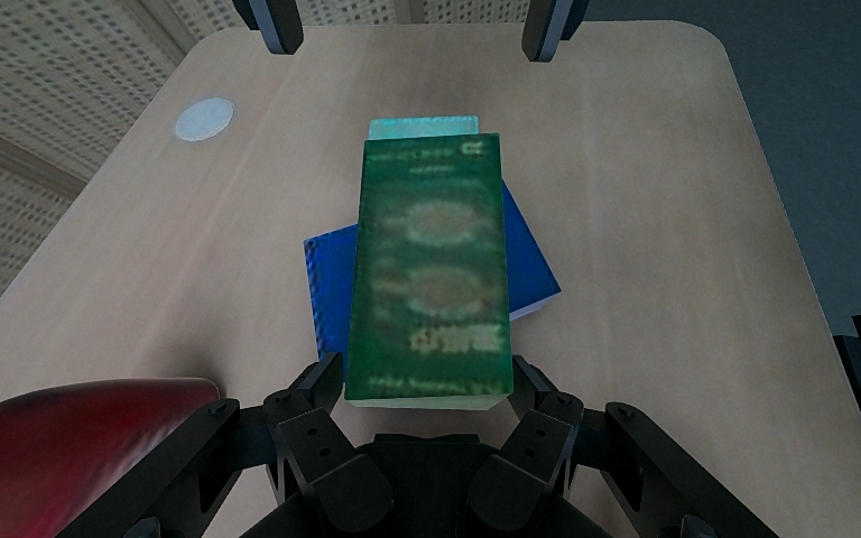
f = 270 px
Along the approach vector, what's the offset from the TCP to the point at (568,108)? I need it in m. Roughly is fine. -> Around 0.16 m forward.
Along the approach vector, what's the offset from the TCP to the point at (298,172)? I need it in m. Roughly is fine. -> Around 0.16 m forward.
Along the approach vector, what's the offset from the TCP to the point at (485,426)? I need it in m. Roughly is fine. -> Around 0.03 m forward.
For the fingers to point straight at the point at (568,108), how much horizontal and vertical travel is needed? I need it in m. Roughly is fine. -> Move 0.15 m right and 0.21 m up to align with the point at (568,108).
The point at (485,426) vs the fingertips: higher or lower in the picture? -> The point at (485,426) is lower in the picture.
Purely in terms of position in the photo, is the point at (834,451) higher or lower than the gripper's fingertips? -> The point at (834,451) is lower in the photo.
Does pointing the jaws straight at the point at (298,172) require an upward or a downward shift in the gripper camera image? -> Up, as the camera sees it.
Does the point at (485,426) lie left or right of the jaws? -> Easy: right.
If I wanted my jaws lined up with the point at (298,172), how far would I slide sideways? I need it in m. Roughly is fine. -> It comes to 0.13 m left.
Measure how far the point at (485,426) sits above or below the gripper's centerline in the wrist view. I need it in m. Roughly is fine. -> 0.06 m down in the tool frame.
